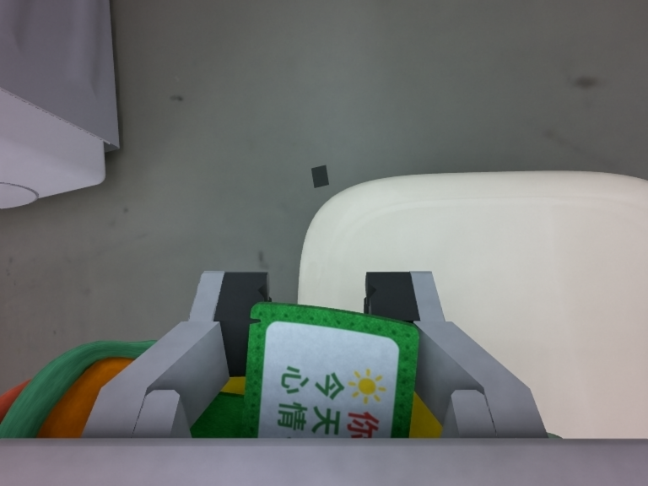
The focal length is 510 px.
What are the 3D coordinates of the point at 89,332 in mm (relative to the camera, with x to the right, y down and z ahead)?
(-254, 97, 549)

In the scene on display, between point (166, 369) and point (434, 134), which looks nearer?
point (166, 369)

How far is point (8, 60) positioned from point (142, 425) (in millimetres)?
456

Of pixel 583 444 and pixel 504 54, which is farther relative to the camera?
pixel 504 54

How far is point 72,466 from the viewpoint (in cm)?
6.7

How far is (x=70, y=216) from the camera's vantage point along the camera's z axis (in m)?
0.58

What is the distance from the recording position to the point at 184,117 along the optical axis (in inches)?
21.89

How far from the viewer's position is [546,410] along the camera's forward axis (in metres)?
0.28

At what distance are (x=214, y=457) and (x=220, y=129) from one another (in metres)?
0.51

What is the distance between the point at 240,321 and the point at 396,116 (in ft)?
1.40

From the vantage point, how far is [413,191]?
0.32m

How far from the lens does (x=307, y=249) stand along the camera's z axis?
0.34 metres

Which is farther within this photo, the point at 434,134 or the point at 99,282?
the point at 99,282

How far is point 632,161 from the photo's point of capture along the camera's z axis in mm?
437

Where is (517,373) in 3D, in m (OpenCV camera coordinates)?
(0.110, 0.074, 0.289)

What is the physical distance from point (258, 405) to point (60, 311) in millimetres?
538

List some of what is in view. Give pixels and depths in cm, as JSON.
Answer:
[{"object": "filter cover", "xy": [12, 194], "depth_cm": 50.8}]

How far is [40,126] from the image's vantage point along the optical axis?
0.45 m
